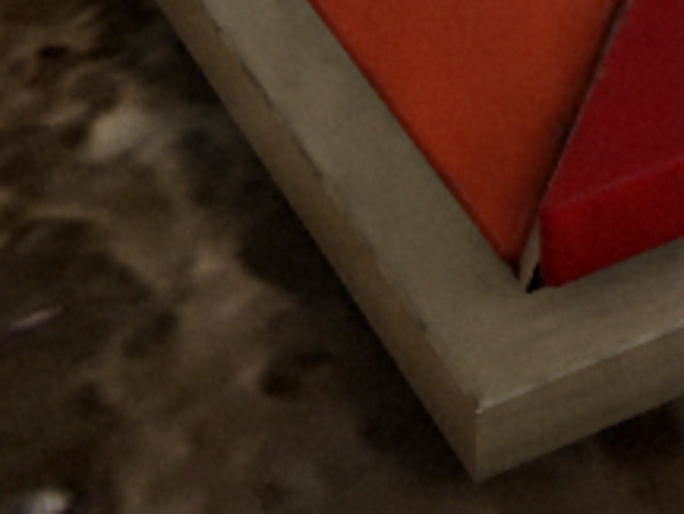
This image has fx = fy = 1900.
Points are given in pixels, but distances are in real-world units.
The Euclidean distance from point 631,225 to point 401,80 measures 3.2 cm.
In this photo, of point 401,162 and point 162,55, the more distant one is point 162,55.
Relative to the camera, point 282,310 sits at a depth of 19.3 cm.
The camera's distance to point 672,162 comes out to 17.4 cm.
